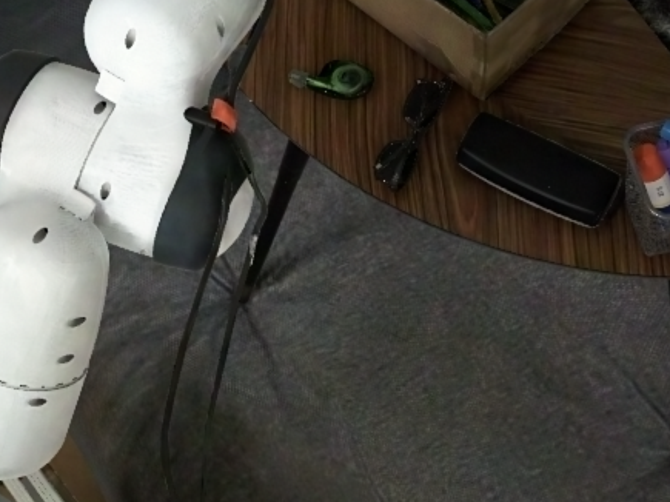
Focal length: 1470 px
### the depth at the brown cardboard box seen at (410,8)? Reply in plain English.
Roughly 57.4 inches.

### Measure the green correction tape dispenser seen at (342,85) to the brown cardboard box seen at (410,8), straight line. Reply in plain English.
4.1 inches

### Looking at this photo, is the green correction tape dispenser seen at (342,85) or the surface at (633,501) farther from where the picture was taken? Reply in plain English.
The surface at (633,501) is farther.

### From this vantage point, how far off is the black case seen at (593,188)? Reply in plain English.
The black case seen at (593,188) sits about 54.8 inches away.

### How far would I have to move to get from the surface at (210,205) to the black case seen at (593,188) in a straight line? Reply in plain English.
It comes to 20.2 inches.

